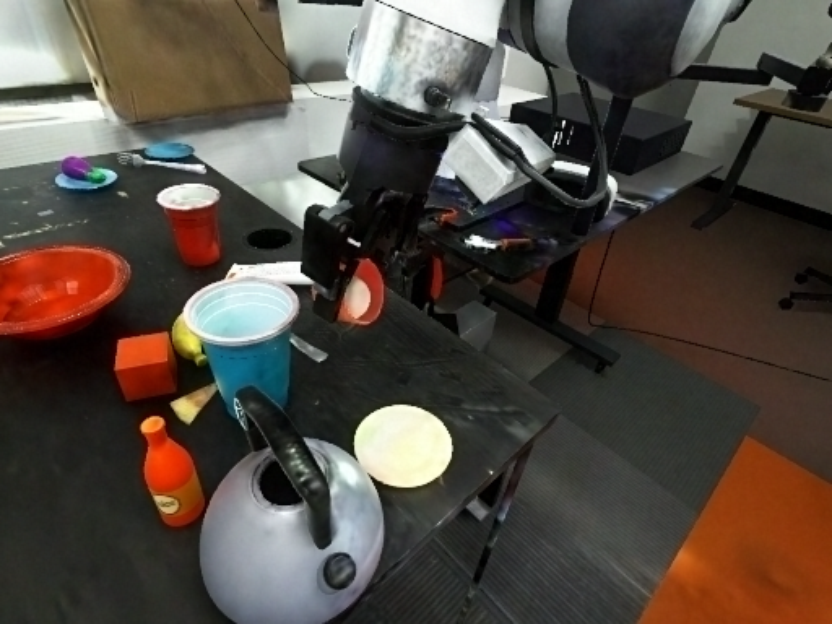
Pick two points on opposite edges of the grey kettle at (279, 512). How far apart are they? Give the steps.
Actual size ≈ 12.5 cm
Opposite edges: (213, 496), (383, 538)
Apparent size = √((383 - 213)² + (538 - 496)²) = 175 px
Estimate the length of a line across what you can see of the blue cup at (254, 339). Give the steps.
Actual size ≈ 14.1 cm
Opposite edges: (224, 279), (287, 402)
Apparent size = √((287 - 224)² + (402 - 279)²) = 138 px
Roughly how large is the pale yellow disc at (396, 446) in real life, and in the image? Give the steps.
Actual size ≈ 9.5 cm
Opposite edges: (354, 446), (451, 446)
Apparent size = 451 - 354 = 97 px
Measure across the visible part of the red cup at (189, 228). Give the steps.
Actual size ≈ 11.6 cm
Opposite edges: (189, 184), (189, 264)
Apparent size = 264 - 184 = 80 px
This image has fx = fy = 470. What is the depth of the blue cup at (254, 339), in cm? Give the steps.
Depth = focal length · actual size / apparent size = 470 · 14.1 / 138 = 48.0 cm
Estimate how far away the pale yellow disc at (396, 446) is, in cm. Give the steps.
Depth = focal length · actual size / apparent size = 470 · 9.5 / 97 = 46.0 cm
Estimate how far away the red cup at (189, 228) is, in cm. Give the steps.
Depth = focal length · actual size / apparent size = 470 · 11.6 / 80 = 68.2 cm
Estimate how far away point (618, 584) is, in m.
1.11
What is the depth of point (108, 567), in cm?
35.0
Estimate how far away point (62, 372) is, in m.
0.50
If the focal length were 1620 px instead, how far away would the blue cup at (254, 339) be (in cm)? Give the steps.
Depth = focal length · actual size / apparent size = 1620 · 14.1 / 138 = 165.5 cm
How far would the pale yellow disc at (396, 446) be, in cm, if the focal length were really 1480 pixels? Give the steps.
Depth = focal length · actual size / apparent size = 1480 · 9.5 / 97 = 144.9 cm
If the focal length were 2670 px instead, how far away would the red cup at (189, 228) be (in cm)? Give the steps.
Depth = focal length · actual size / apparent size = 2670 · 11.6 / 80 = 387.1 cm
